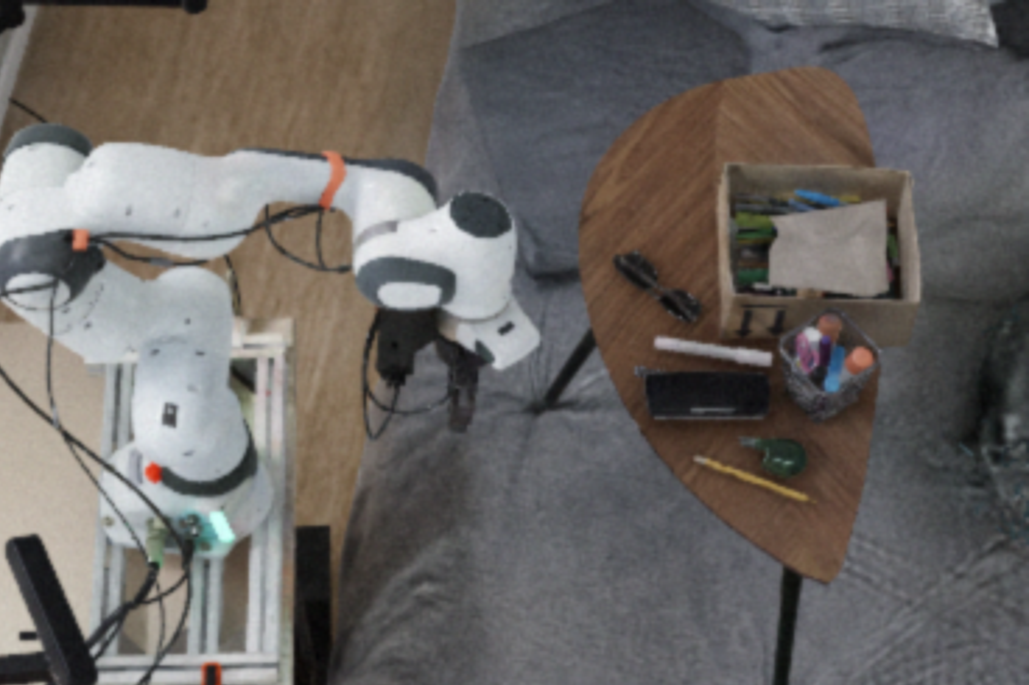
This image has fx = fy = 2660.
Give your best guess for how wide the crumpled paper @ column 809, row 253 is. 0.14m
What's the depth to the pen holder @ column 843, row 401? 3.30m
What is the depth value of the crumpled paper @ column 809, row 253? 3.34m
